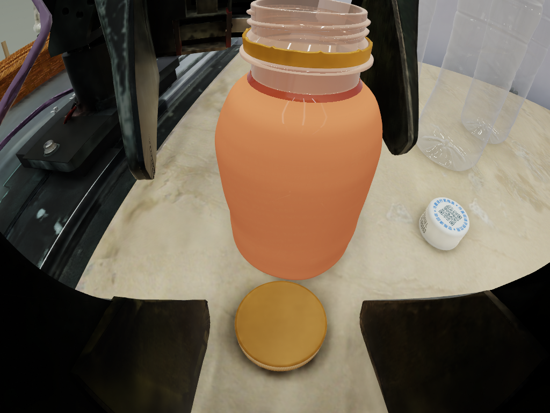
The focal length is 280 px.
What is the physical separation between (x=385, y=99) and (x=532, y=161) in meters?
0.258

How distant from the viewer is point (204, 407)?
0.092 meters

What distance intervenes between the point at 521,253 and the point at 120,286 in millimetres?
256

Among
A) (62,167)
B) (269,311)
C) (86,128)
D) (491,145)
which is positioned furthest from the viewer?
(491,145)

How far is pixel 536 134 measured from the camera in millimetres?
247

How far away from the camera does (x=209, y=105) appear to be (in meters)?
0.245

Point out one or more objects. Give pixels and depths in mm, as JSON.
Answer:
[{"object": "orange bottle cap", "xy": [296, 315], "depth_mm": 110}, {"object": "white bottle cap", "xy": [440, 219], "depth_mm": 137}, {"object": "clear bottle", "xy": [490, 72], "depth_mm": 120}]

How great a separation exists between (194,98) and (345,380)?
0.967 feet

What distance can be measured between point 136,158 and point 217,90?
0.715ft

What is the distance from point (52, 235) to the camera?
14.6 centimetres

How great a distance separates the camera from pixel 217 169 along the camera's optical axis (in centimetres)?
18.6

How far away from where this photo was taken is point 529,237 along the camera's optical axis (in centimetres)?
14.4

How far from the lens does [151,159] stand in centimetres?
8.8

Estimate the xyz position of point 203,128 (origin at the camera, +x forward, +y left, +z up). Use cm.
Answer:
(21.9, 6.0, 6.5)

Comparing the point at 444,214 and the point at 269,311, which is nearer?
the point at 269,311

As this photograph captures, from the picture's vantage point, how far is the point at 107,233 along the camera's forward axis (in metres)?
0.150

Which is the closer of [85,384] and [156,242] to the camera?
[85,384]

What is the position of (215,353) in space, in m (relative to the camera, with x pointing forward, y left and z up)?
(0.109, 0.026, -0.065)
